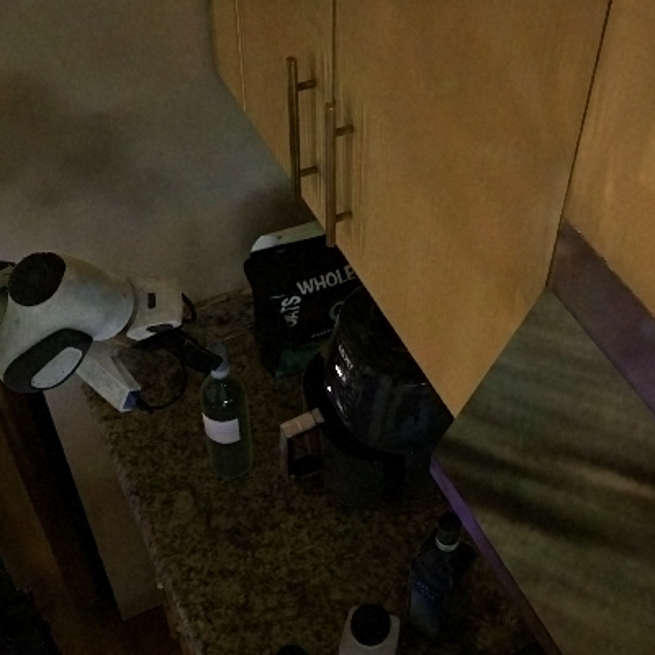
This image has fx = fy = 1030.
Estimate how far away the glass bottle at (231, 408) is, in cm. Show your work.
Real size ≈ 7.3 cm
Edges: (201, 411), (248, 407)
Apparent size = √((248 − 201)² + (411 − 407)²) = 47 px
Distance from the camera = focal length × real size ÷ apparent size = 1030 × 7.3 ÷ 47 = 160.0 cm
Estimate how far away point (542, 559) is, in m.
0.75
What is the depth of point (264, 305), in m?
1.84
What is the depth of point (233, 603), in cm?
160.6
